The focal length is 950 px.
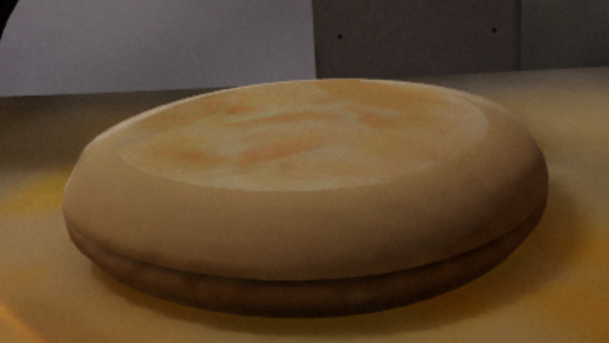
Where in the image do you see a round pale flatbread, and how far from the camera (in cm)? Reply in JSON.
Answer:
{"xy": [345, 223], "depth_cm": 18.2}

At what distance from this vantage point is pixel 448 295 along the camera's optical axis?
0.637 ft

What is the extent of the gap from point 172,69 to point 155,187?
187.6 cm

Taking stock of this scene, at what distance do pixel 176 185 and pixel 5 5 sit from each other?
6.15 inches

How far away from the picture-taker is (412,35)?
0.84m

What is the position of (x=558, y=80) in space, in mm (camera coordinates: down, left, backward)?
(-33, -91, -342)

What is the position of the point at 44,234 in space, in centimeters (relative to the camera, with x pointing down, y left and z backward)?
(1.6, 6.7, -24.1)

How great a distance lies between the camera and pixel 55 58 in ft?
6.78

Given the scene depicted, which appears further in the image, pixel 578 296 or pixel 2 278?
pixel 2 278

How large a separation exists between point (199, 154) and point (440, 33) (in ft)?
2.15

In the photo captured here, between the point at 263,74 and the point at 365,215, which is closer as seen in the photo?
the point at 365,215

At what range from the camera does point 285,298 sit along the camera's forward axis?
0.18 metres

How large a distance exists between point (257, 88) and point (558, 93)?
0.380ft

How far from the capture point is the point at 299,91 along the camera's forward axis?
0.861ft

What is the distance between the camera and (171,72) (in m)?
2.05

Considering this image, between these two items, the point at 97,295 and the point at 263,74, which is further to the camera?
the point at 263,74

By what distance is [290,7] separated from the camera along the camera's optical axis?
196.8 cm

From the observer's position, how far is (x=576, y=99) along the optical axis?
0.32 m
